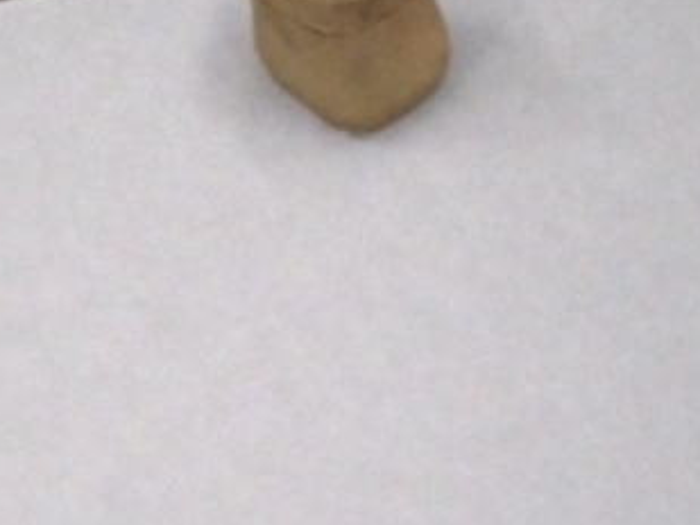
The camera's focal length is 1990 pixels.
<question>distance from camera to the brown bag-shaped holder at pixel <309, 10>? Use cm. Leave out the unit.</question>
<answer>81.4</answer>
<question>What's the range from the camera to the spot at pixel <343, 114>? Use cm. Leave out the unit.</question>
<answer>84.7</answer>
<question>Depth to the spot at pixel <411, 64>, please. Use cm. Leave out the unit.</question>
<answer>84.4</answer>
